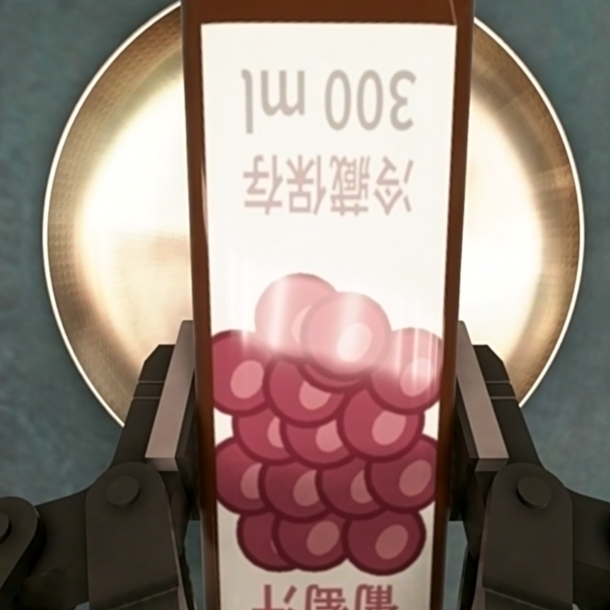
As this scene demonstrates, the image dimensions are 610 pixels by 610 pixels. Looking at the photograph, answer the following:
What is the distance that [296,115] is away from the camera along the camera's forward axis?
3.43 inches

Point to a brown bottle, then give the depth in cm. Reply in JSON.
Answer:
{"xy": [360, 550], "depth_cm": 10.0}

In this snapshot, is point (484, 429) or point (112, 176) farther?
point (112, 176)

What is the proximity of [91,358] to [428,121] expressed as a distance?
0.110 meters

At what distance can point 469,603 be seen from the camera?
0.091 metres

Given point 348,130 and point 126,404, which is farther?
point 126,404

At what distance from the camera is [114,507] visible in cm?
8.4

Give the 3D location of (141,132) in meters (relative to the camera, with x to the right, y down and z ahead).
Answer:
(-0.043, -0.045, 0.143)

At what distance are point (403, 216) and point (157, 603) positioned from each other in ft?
0.220

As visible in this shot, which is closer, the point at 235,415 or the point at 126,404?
the point at 235,415

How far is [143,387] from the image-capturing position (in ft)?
0.356

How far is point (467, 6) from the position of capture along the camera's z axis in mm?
86

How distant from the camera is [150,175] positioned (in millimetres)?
147

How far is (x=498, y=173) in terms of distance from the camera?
0.477 ft

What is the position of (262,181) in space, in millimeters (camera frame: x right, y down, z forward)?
(-7, -20, 89)

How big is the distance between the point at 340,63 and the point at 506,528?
0.249 ft

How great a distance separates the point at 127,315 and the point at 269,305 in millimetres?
76

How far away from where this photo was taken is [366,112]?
87 millimetres
